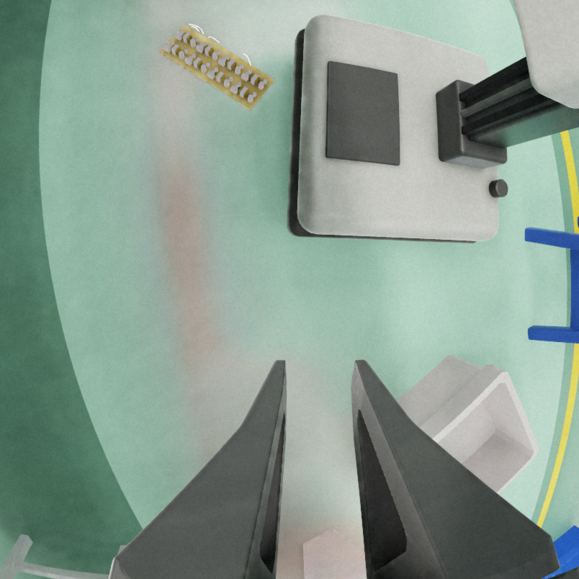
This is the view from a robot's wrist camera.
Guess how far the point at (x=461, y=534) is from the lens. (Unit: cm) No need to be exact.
4 cm

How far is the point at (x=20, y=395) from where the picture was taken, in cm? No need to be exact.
75 cm

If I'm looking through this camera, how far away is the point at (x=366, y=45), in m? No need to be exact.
0.56 m

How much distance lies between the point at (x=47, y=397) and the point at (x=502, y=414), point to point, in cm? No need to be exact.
127 cm

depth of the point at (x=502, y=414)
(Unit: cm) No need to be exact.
85 cm

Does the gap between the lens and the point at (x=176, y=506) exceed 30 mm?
yep

